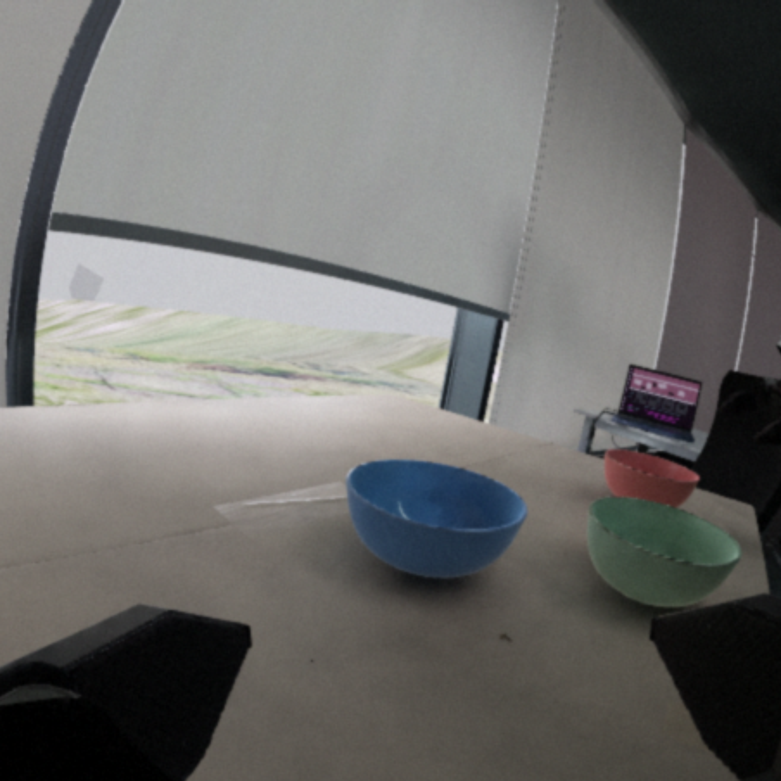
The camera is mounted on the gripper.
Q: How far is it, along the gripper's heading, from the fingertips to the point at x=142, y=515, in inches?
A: Looks like 8.6 inches.
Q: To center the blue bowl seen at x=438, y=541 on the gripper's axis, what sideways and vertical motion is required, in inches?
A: Move 0.2 inches to the left and 0.7 inches down.
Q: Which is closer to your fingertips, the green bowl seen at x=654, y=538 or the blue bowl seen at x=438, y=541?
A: The blue bowl is the closer one.
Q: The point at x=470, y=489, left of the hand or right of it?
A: Easy: right.
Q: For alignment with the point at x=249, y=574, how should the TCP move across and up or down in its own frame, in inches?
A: The alignment correction needed for the point at x=249, y=574 in the gripper's own frame is 5.0 inches to the left and 1.8 inches down.
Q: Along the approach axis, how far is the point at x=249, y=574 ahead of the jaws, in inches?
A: Roughly 7.5 inches.
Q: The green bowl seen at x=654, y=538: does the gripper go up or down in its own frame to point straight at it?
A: In the end effector's frame, the vertical direction toward the green bowl seen at x=654, y=538 is down.
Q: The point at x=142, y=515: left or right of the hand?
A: The point at x=142, y=515? left.
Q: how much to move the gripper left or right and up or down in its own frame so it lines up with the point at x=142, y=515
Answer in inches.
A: The alignment correction needed for the point at x=142, y=515 in gripper coordinates is 9.2 inches to the left and 0.7 inches down.
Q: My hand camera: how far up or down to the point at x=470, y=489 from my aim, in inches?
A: 0.2 inches up relative to the gripper axis.
